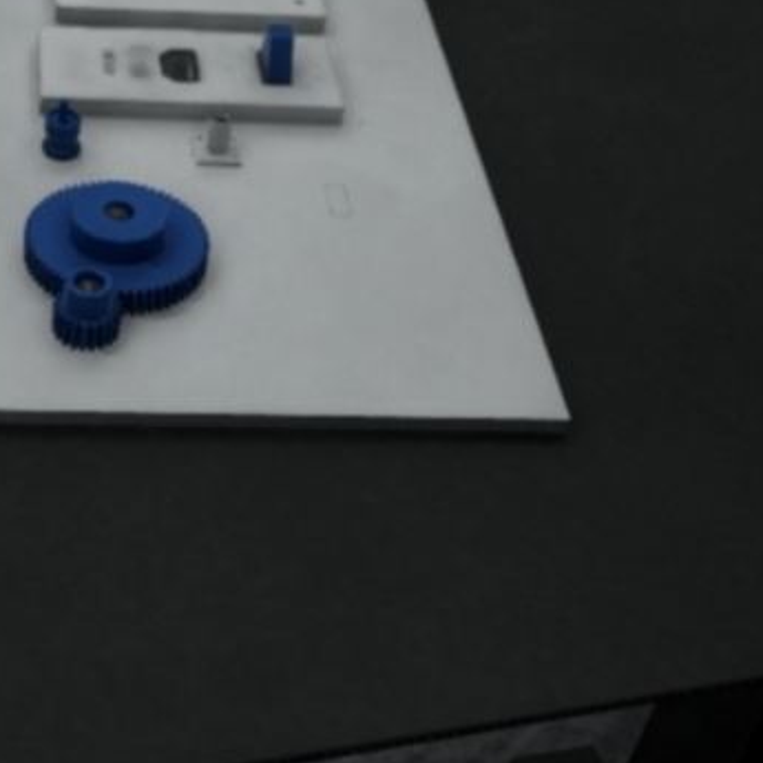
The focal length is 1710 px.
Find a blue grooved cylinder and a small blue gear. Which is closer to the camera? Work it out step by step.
Blue grooved cylinder: pixel (65, 147), depth ≈ 62.3 cm
Small blue gear: pixel (100, 328), depth ≈ 54.5 cm
Depths: 54.5 < 62.3
Answer: small blue gear
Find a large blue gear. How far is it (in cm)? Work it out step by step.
Location: (144, 277)
Edge pixels: (27, 219), (205, 270)
Size in pixels = √((205 - 27)² + (270 - 219)²) = 185 px
Actual size ≈ 6.3 cm
Depth = focal length × actual size / size in pixels = 1710 × 6.3 / 185 = 58.2 cm
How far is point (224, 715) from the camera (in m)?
0.46
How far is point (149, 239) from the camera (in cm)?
56.4
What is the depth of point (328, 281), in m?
0.59
